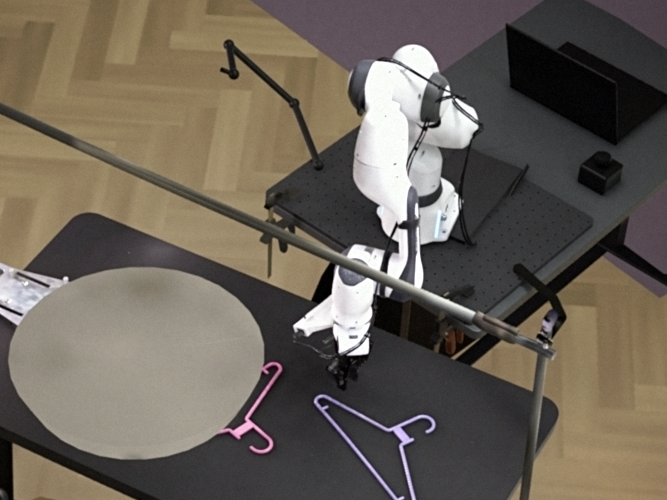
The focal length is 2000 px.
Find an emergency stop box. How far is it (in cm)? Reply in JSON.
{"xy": [604, 172], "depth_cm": 487.9}
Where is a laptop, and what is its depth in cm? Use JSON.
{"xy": [566, 81], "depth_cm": 498.7}
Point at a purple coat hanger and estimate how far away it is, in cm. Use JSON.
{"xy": [395, 430], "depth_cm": 445.7}
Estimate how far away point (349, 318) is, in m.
4.275
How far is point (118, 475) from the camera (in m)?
4.364
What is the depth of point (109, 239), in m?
4.886
